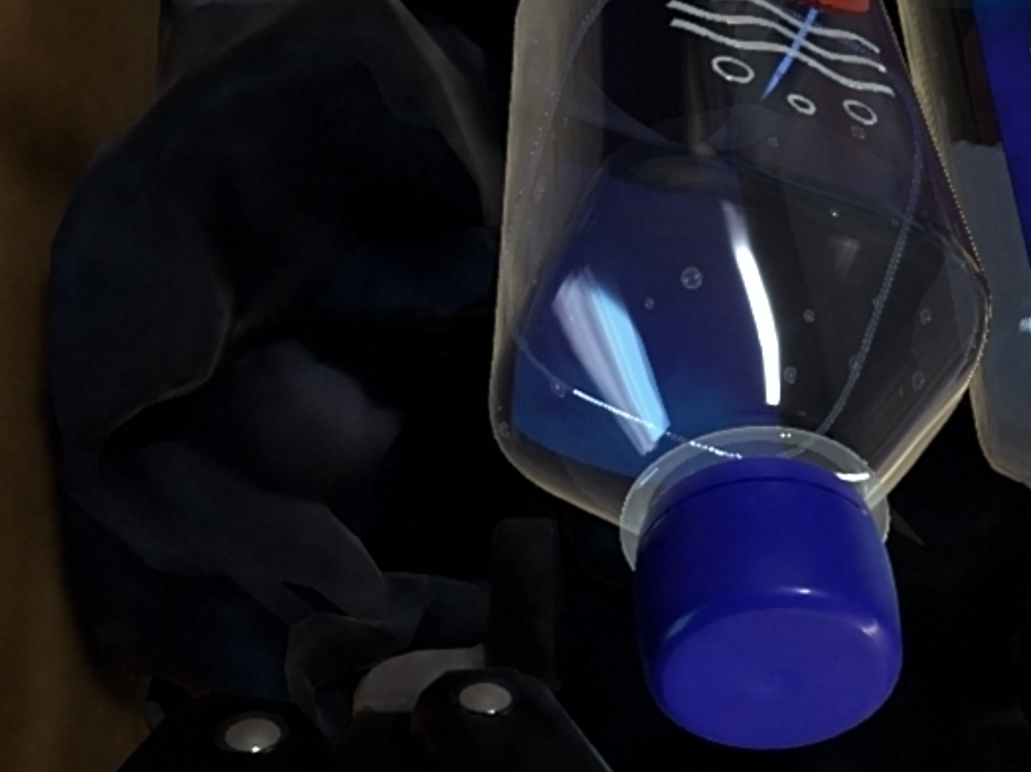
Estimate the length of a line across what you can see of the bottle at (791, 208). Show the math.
Physical size: about 7.1 cm
Edges: (506, 189), (965, 221)
Size in the image = sqrt((965 - 506)^2 + (221 - 189)^2) = 460 px
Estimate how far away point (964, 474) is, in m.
0.24
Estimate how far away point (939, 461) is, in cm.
24.5
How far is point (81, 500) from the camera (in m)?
0.24
